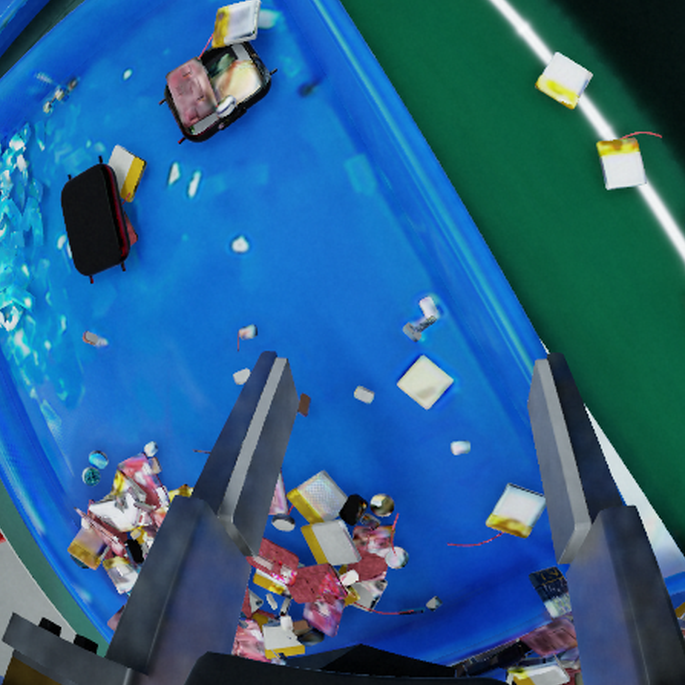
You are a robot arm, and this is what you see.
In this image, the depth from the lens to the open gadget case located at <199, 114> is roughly 16.5 centimetres.
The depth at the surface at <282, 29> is 16.2 centimetres.
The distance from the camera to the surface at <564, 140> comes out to 15.6 centimetres.
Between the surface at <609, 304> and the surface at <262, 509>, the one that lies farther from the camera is the surface at <609, 304>.
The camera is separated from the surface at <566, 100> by 15.0 centimetres.
